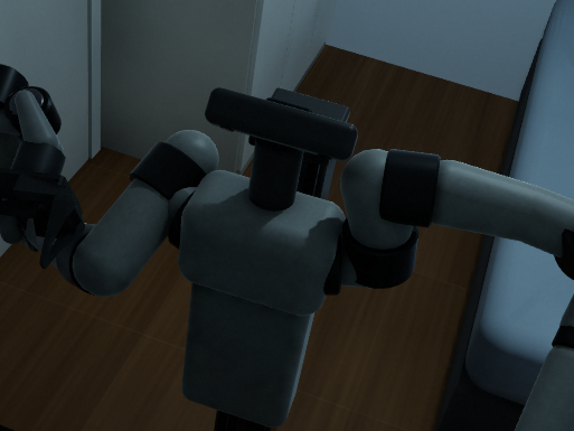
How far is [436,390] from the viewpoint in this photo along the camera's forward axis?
8.063ft

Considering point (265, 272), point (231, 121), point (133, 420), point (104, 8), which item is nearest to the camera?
point (231, 121)

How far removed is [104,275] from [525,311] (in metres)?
1.154

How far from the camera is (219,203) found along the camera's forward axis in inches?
43.52

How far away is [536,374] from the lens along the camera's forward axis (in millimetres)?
1938

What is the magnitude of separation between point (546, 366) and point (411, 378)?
5.040 ft

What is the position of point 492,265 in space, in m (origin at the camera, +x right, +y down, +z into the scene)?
(0.495, 0.121, 2.149)

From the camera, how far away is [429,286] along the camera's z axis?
108.92 inches

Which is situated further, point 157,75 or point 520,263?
point 157,75

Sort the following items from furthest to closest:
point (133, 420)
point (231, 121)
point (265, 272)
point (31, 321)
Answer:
point (31, 321) > point (133, 420) > point (265, 272) > point (231, 121)

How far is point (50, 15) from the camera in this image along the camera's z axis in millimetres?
2431

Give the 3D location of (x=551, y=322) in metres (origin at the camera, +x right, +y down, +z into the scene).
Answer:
(0.578, 0.235, 1.958)

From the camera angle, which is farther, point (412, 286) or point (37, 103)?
point (412, 286)

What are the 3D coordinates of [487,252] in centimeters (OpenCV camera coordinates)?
(55.8, 10.3, 249.0)

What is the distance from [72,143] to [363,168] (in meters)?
1.957

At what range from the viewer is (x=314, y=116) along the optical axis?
1.023 metres

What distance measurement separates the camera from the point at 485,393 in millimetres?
2055

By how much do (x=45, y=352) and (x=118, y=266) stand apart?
4.456 feet

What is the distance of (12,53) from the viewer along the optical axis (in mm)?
2301

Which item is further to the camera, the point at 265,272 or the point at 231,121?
the point at 265,272

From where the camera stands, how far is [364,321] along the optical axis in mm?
2613

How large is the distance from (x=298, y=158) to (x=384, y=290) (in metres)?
1.707

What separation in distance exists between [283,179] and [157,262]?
1657 mm
